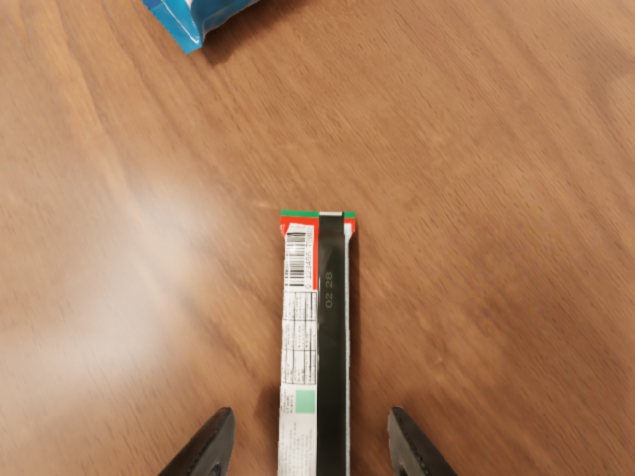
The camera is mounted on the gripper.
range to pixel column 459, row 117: 0.116 m
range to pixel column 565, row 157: 0.112 m
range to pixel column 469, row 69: 0.119 m
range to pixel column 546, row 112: 0.116 m
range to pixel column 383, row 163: 0.112 m
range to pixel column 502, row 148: 0.113 m
